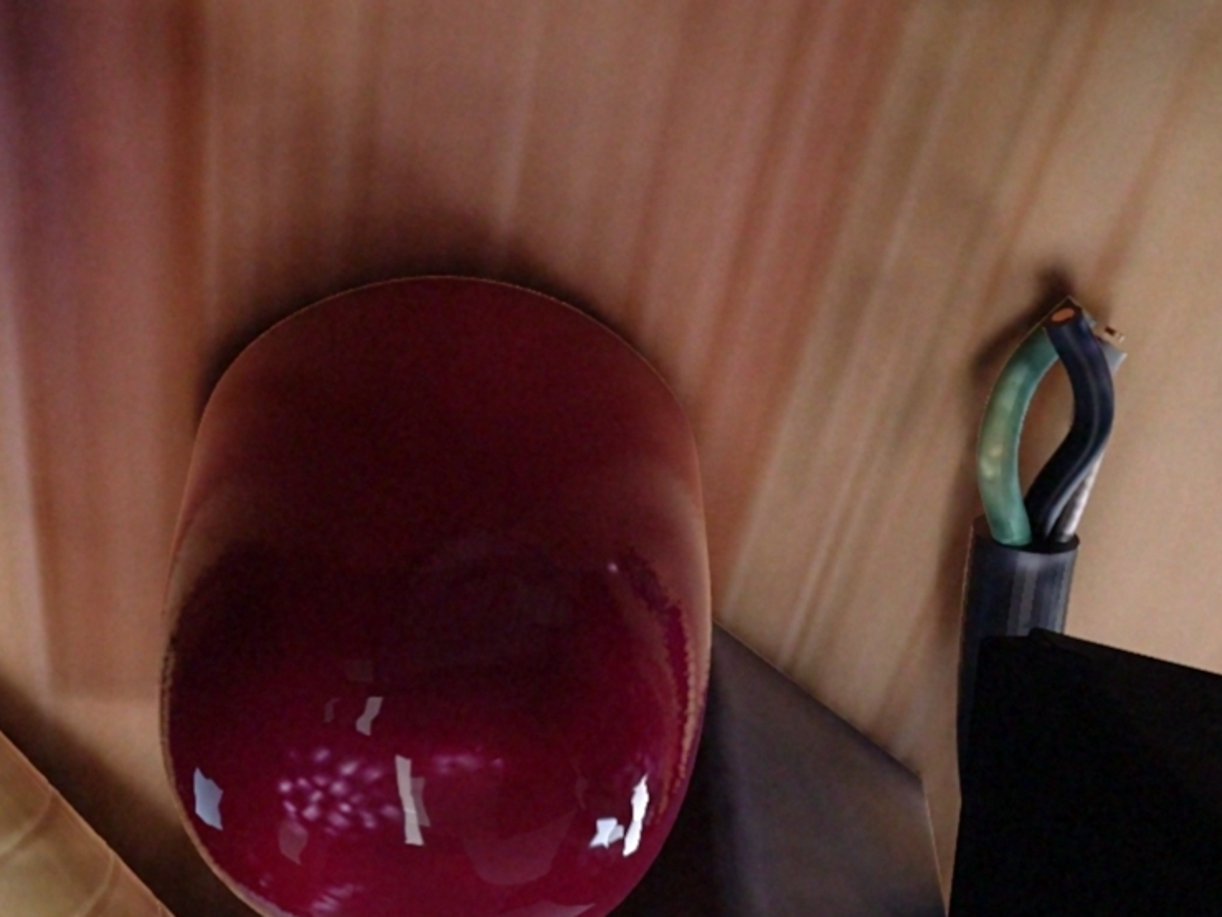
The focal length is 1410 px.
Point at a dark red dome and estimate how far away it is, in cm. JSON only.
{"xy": [453, 757], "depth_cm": 8.0}
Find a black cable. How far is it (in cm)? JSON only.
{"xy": [1009, 565], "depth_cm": 10.6}
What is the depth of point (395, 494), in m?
0.09
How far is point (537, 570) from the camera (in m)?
0.08
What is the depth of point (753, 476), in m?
0.12
